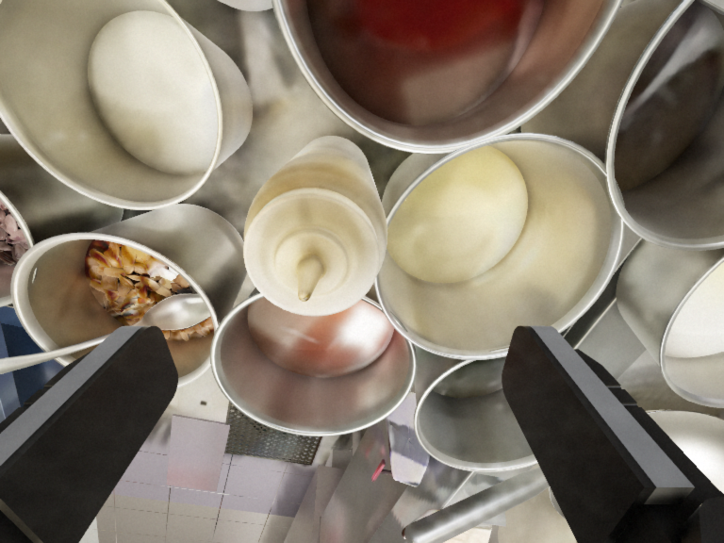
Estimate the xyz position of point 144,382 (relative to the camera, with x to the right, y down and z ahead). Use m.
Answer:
(-0.048, 0.025, 0.070)

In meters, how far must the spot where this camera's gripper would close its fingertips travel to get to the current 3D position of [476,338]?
0.202

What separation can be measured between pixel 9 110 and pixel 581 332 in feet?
1.642

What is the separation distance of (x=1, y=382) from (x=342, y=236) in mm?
766

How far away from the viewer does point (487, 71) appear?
20.1 centimetres

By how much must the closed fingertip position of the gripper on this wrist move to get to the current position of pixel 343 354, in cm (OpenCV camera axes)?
(-1.3, 6.8, 23.6)

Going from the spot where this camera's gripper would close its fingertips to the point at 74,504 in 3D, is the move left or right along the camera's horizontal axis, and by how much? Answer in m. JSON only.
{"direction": "left", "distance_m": 0.043}

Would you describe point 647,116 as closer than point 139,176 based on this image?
No

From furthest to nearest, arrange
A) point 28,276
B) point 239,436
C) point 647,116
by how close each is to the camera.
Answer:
1. point 239,436
2. point 647,116
3. point 28,276

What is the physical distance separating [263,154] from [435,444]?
1.080 ft

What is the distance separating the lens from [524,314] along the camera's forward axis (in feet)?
0.843

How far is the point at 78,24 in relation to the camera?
19.3 centimetres

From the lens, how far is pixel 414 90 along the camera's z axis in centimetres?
20.5

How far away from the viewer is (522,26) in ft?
0.627

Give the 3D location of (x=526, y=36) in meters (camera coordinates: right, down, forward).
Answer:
(0.102, -0.146, 0.193)

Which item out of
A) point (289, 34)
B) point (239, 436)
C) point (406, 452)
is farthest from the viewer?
point (239, 436)

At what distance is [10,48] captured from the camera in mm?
170

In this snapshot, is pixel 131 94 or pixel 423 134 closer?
pixel 423 134

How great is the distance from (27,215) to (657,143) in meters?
0.479

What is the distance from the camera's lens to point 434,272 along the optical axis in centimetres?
31.7

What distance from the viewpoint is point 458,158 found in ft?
0.873

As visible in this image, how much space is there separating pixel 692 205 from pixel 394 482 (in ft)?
2.579

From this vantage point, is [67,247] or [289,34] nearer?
[289,34]

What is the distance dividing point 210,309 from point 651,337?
353mm

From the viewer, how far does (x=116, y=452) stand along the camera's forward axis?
0.062 metres

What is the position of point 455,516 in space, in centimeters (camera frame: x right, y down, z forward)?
(10.5, 27.4, 35.0)

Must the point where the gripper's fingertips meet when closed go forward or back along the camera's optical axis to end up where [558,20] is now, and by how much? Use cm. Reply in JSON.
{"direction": "forward", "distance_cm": 8.9}
